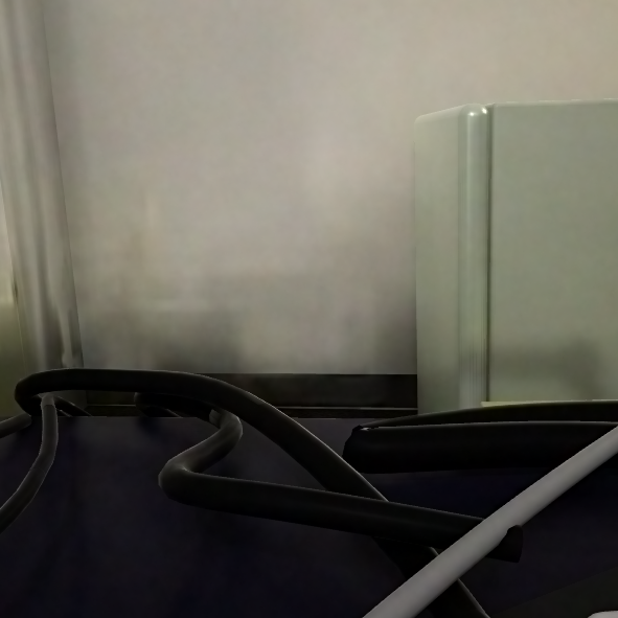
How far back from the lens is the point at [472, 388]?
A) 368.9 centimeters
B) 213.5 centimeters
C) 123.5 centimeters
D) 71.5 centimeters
C)
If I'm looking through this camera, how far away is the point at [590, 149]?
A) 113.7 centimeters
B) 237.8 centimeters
A)
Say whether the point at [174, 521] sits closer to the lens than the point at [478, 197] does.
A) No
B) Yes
B)
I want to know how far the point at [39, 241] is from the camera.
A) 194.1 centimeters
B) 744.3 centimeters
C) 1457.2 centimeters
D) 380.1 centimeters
A)
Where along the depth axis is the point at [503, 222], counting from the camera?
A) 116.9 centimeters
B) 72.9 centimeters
A)
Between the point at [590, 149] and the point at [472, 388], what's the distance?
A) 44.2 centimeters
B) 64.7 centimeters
A)
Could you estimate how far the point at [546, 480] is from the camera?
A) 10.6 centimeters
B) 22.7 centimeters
A)
